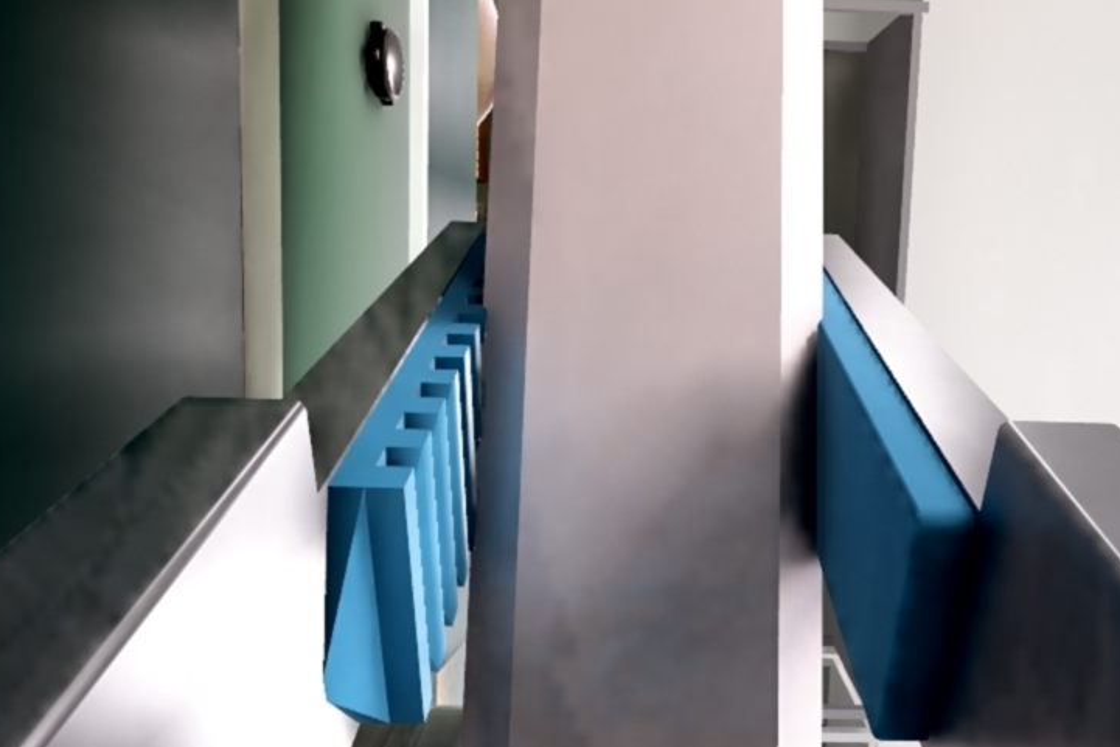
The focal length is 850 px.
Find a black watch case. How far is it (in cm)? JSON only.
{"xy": [381, 75], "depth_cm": 53.7}
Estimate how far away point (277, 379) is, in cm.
40.4
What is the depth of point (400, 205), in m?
0.63
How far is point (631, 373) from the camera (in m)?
0.06
